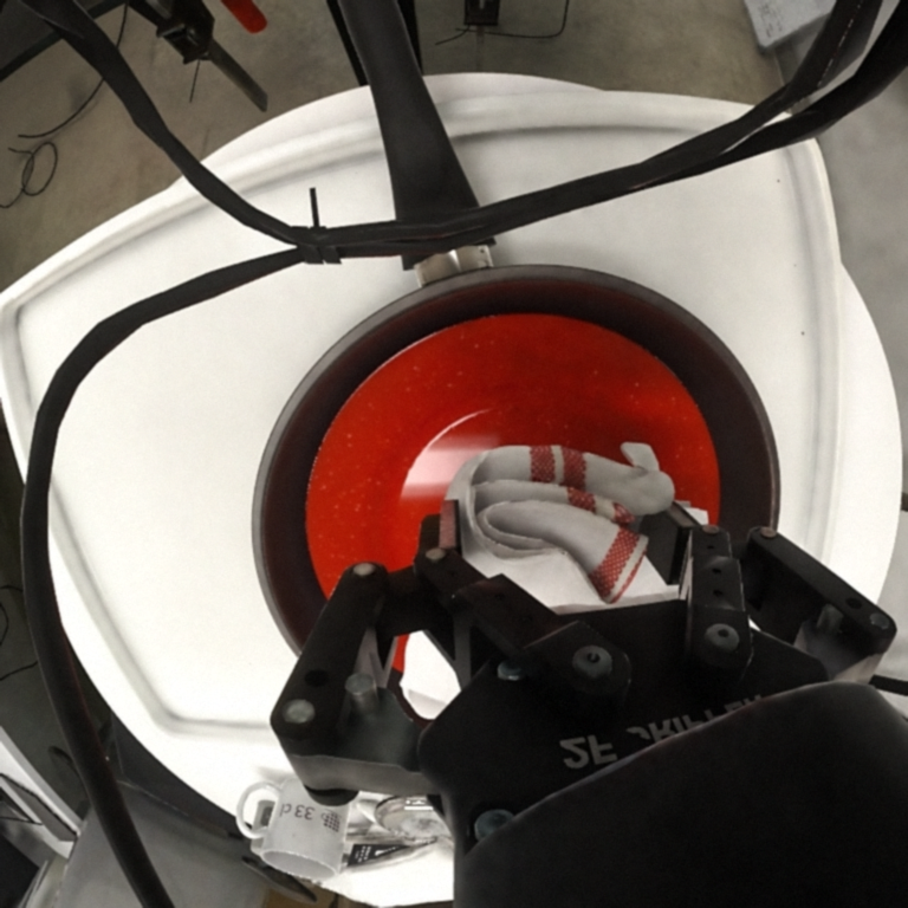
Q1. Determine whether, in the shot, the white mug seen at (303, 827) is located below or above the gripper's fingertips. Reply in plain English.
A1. The white mug seen at (303, 827) appears below the gripper's fingertips in the shot.

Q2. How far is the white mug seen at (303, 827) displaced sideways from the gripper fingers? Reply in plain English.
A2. From here, 18.2 centimeters left.

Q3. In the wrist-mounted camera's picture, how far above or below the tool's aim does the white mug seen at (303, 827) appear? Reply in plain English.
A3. That's 36.7 centimeters down, gripper frame.

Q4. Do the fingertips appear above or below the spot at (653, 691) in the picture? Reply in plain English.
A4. The fingertips appear above the spot at (653, 691) in the picture.

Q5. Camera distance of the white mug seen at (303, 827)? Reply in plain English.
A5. The white mug seen at (303, 827) sits about 30.6 centimeters away.

